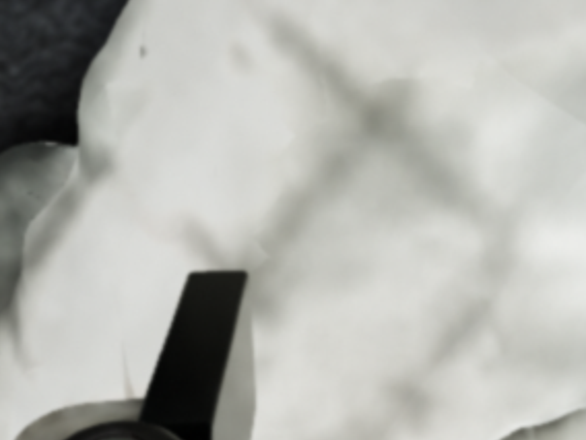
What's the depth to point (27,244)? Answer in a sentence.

The distance from the camera to point (27,244) is 9.1 inches.

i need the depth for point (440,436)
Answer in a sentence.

Point (440,436) has a depth from the camera of 8.1 inches.

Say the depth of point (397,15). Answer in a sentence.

The range from the camera to point (397,15) is 6.9 inches.

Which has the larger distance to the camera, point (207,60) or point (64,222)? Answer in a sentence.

When point (207,60) and point (64,222) are compared by camera distance, the farther is point (64,222).

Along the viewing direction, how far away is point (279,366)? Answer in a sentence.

The camera is separated from point (279,366) by 7.5 inches.

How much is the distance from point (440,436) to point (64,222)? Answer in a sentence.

Measured point to point, point (440,436) and point (64,222) are 3.0 inches apart.

